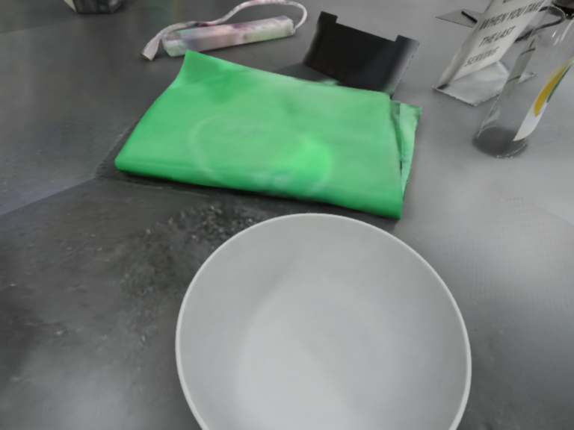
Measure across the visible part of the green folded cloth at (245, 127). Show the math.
Physical size ≈ 33.9 cm
Edges: (148, 109), (411, 158)
Apparent size = √((411 − 148)² + (158 − 109)²) = 268 px
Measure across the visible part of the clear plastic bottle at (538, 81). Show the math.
Physical size ≈ 5.7 cm
Edges: (512, 67), (554, 91)
Apparent size = √((554 − 512)² + (91 − 67)²) = 48 px
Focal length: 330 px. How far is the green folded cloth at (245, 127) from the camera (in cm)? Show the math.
Distance = focal length × physical size / apparent size = 330 × 33.9 / 268 = 41.7 cm
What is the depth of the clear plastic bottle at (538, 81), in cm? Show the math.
Distance = focal length × physical size / apparent size = 330 × 5.7 / 48 = 39.2 cm
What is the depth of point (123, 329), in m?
0.26
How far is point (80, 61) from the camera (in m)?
0.62
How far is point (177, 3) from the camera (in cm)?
88.3
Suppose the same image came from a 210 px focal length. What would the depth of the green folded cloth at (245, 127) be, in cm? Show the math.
Distance = focal length × physical size / apparent size = 210 × 33.9 / 268 = 26.6 cm
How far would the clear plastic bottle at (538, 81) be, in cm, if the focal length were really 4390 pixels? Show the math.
Distance = focal length × physical size / apparent size = 4390 × 5.7 / 48 = 521.3 cm
